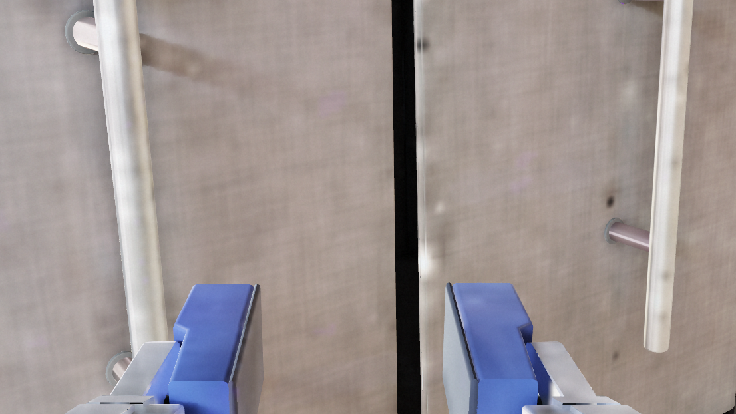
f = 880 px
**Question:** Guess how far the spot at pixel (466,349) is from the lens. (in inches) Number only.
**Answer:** 5.2

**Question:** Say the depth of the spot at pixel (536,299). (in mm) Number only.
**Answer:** 350

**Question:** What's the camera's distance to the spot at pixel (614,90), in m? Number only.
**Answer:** 0.349

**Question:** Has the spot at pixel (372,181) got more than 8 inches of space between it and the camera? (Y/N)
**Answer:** Y

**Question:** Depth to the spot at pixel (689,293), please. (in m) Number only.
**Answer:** 0.411

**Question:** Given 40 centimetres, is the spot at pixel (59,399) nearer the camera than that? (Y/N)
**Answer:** Y

